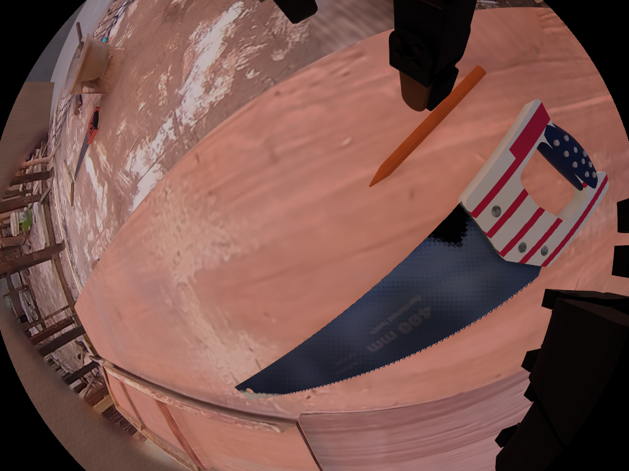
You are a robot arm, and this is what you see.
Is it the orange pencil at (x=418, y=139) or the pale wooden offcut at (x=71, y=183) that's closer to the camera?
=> orange pencil
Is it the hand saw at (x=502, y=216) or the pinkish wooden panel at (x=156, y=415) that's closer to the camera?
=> hand saw
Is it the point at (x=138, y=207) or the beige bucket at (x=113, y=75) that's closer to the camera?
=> point at (x=138, y=207)
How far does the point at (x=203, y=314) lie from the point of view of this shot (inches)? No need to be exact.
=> 11
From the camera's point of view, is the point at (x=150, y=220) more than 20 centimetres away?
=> yes
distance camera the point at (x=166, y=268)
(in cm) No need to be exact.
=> 29
